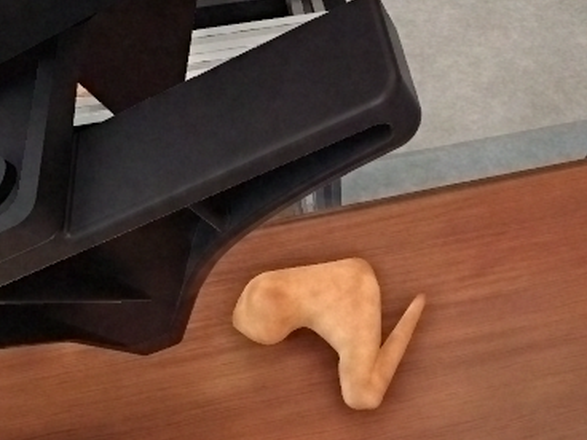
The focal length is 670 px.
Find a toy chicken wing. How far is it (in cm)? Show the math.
Location: (318, 302)
Endpoints: (255, 277), (401, 358)
Size in pixels = sqrt((401 - 255)^2 + (358 - 277)^2) = 167 px
True size: about 6.2 cm
Distance from the camera = focal length * true size / size in pixels = 670 * 6.2 / 167 = 24.9 cm
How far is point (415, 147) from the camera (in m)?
1.187
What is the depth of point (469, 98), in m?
1.261
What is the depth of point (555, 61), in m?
1.322
